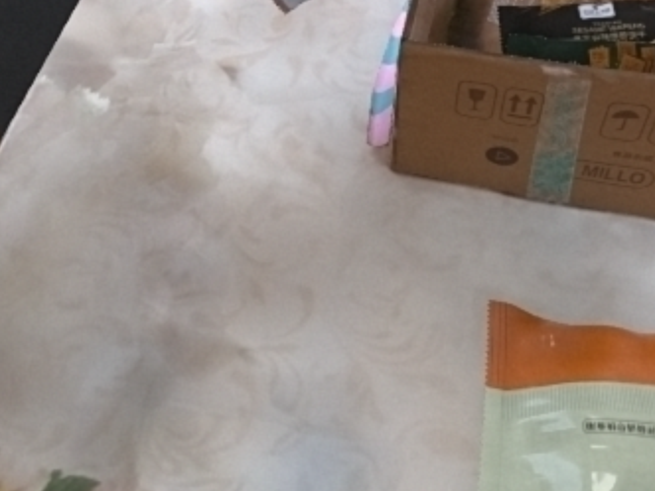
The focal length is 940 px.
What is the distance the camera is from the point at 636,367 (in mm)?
401

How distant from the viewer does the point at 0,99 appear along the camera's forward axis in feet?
2.640

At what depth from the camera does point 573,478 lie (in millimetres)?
382

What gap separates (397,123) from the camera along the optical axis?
46.9 centimetres

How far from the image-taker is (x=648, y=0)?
0.520m

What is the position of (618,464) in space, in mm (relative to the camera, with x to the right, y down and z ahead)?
(110, 83, 379)

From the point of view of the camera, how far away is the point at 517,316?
43.9 centimetres

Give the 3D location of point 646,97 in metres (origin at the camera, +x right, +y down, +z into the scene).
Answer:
(0.138, -0.065, 0.415)

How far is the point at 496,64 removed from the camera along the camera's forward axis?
16.34 inches

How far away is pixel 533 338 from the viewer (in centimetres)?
42.6

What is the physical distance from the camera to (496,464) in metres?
0.402

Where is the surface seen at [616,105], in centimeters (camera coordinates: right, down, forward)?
(12.7, -6.3, 42.3)

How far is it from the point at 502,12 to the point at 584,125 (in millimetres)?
116
